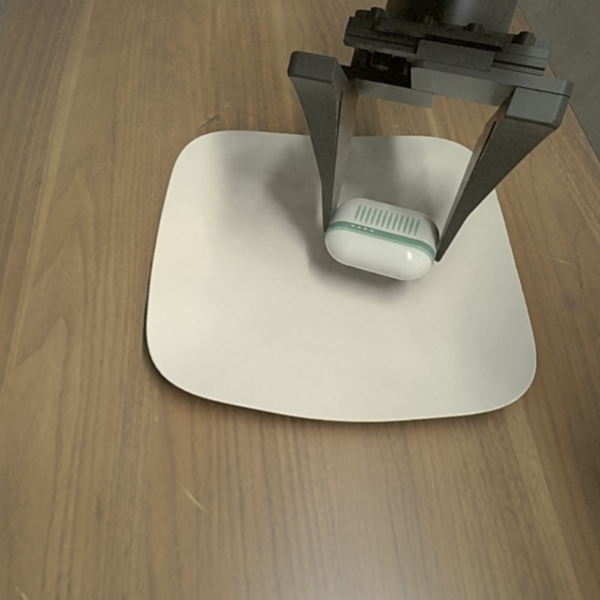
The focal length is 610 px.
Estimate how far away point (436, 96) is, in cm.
48.3
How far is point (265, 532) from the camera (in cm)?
29.5
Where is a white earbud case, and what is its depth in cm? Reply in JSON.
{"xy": [391, 254], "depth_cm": 32.7}
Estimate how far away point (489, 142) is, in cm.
26.6
